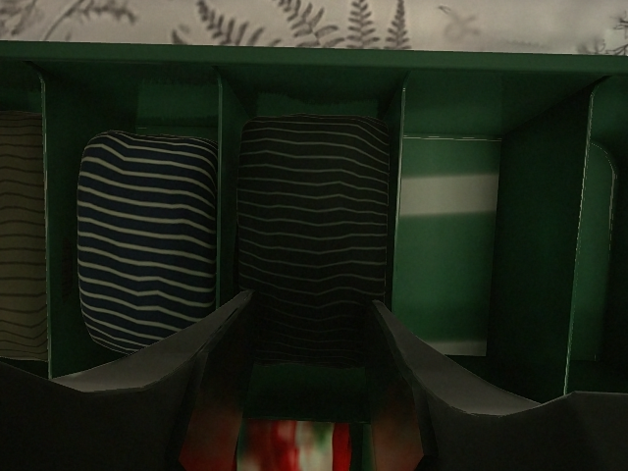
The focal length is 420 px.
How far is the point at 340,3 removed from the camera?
198 mm

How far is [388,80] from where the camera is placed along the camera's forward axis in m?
0.136

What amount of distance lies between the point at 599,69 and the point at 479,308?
0.401 feet

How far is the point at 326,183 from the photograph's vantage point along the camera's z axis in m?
0.138

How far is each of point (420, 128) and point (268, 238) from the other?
9.6 centimetres

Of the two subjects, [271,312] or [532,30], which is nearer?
[271,312]

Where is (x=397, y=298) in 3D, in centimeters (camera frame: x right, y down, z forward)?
(4.2, 3.1, 20.7)

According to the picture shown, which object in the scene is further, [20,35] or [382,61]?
[20,35]

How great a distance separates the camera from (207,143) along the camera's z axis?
149 millimetres

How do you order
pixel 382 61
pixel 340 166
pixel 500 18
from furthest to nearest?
1. pixel 500 18
2. pixel 340 166
3. pixel 382 61

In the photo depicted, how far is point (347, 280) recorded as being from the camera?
139 millimetres

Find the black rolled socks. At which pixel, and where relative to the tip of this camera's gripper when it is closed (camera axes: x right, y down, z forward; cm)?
(341, 172), offset (1.0, -4.0, -0.3)

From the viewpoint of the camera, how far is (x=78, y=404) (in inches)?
1.81

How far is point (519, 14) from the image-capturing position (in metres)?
0.196

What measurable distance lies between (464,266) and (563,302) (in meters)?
0.063

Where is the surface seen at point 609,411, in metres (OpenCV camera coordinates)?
(0.023, 0.014, 0.032)

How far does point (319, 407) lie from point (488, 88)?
126 millimetres

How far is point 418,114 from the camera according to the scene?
17.0cm
